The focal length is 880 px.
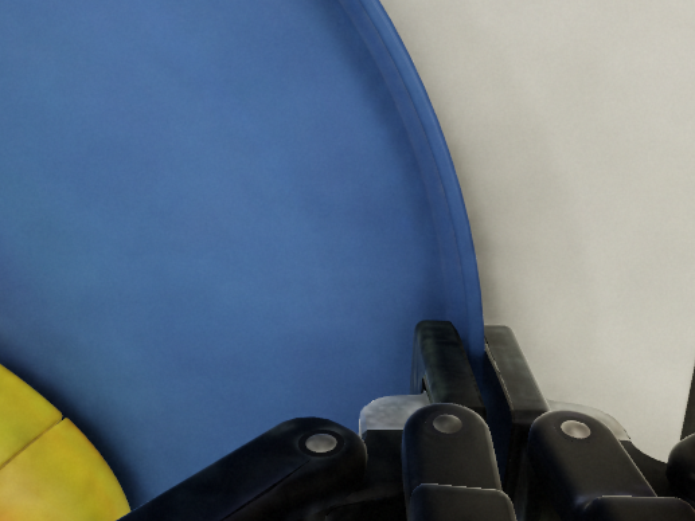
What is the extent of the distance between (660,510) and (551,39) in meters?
0.09

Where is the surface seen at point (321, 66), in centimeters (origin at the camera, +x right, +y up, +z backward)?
(-0.5, 3.6, -16.4)

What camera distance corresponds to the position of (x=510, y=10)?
0.532 ft

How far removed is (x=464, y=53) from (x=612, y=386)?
73 mm

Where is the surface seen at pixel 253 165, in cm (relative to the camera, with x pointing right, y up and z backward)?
(-1.9, 1.9, -17.4)

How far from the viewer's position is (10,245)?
0.20 metres

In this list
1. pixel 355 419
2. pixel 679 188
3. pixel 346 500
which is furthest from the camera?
pixel 355 419

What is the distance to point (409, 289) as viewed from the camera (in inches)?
6.78

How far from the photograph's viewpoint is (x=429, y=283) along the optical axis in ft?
0.56

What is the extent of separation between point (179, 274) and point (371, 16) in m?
0.07

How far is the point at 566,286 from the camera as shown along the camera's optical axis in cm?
17.5

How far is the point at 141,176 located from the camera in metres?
0.18

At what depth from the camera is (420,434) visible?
0.12 meters

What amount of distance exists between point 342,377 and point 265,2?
0.251 ft

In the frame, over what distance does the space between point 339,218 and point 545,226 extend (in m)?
0.04

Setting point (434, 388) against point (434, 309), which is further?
point (434, 309)

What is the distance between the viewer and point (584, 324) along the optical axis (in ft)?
0.58

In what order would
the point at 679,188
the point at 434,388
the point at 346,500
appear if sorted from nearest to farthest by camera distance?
the point at 346,500 < the point at 434,388 < the point at 679,188

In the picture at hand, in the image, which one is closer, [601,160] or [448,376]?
[448,376]

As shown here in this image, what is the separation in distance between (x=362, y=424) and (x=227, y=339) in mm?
60

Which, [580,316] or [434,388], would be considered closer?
[434,388]

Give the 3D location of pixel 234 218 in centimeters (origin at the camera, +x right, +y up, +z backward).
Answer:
(-2.3, 0.9, -17.8)

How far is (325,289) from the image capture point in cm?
17.7
